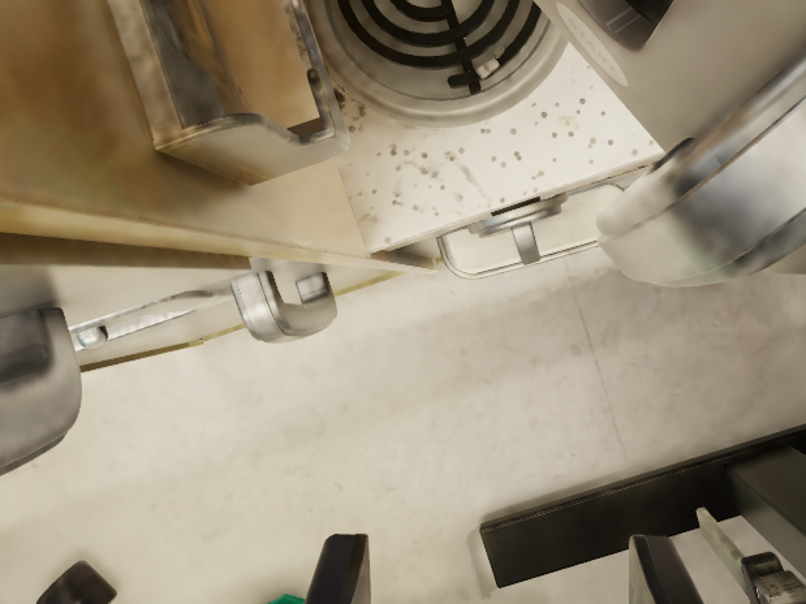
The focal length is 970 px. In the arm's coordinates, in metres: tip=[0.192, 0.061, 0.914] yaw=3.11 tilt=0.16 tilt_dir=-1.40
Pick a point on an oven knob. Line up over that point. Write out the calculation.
Oven knob: pixel (524, 245)
Going straight down, the gripper lands at: (497, 322)
Error right in the picture ≈ 0.015 m
Error up in the picture ≈ 0.068 m
Picture right, in the arm's axes = (cos(yaw), sin(yaw)) = (cos(3.11), sin(3.11)) = (-1.000, 0.032)
Picture up, in the arm's axes = (-sin(yaw), cos(yaw)) = (-0.032, -1.000)
Move = error right * picture right + error up * picture up = 0.015 * (-1.000, 0.032) + 0.068 * (-0.032, -1.000) = (-0.017, -0.068) m
Target = tip + move = (0.192, 0.061) + (-0.017, -0.068) = (0.175, -0.007) m
Length of the move = sqrt((-0.017)^2 + (-0.068)^2) = 0.070 m
Already lined up (within 0.02 m)? 0.070 >= 0.02, so no
